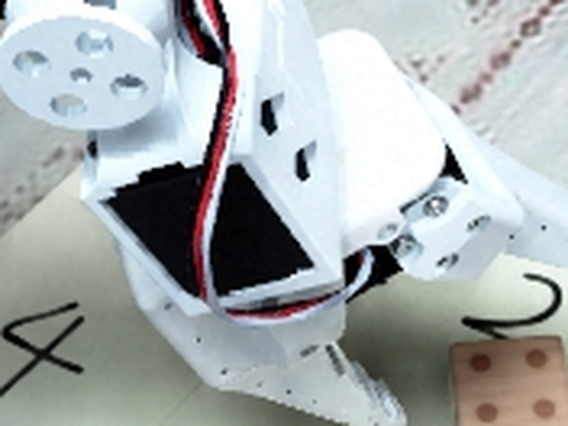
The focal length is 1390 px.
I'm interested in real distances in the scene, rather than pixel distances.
Input: For the log: distance between the spot at pixel (43,175) and the spot at pixel (514,79)?
Output: 156 millimeters
Input: Out of the spot at pixel (253,156) and the spot at pixel (56,275), which is closer in?
Output: The spot at pixel (253,156)
Input: Camera distance of the spot at pixel (130,266)?
Output: 265 millimeters
